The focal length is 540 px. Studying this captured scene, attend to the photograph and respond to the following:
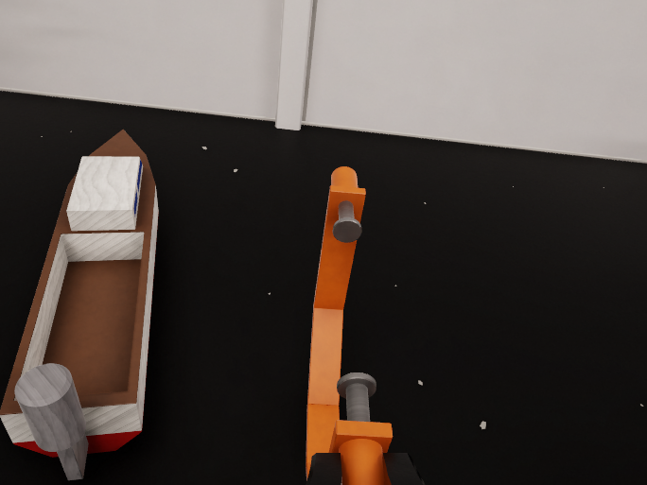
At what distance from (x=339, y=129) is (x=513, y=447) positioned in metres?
0.327

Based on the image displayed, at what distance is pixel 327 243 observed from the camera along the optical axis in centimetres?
22.7

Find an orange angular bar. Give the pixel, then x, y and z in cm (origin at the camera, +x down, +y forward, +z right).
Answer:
(357, 460), at (5.2, 12.7, 0.8)

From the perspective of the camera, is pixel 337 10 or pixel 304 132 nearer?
pixel 337 10

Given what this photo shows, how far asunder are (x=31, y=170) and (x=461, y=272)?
0.321m

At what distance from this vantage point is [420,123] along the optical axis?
504 millimetres

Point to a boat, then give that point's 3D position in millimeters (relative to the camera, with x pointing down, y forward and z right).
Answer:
(58, 380), at (48, 186, -92)

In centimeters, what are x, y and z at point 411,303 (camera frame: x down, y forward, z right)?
(3.8, 33.9, 5.6)

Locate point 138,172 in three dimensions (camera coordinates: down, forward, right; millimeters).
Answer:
(-43, 332, -114)

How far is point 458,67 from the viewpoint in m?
0.470

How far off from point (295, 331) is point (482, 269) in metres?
0.144

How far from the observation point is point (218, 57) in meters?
0.469

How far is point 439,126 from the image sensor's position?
1.657 feet

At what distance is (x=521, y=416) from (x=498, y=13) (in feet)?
1.053

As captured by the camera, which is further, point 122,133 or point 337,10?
point 337,10

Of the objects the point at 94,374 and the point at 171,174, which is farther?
the point at 171,174

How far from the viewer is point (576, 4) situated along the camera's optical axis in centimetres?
43.5

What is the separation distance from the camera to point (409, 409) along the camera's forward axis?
0.278 meters

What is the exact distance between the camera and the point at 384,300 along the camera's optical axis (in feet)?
1.109
